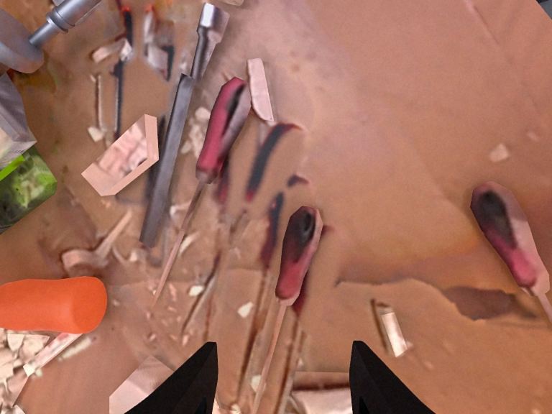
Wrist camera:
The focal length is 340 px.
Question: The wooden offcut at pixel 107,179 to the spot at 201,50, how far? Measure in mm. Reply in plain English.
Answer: Close to 91 millimetres.

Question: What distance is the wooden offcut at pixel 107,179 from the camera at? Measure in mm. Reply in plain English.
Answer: Depth: 202 millimetres.

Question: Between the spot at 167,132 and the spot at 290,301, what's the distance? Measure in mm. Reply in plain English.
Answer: Around 120 millimetres, point to point.

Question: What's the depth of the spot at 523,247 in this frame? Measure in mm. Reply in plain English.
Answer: 169 millimetres, roughly.

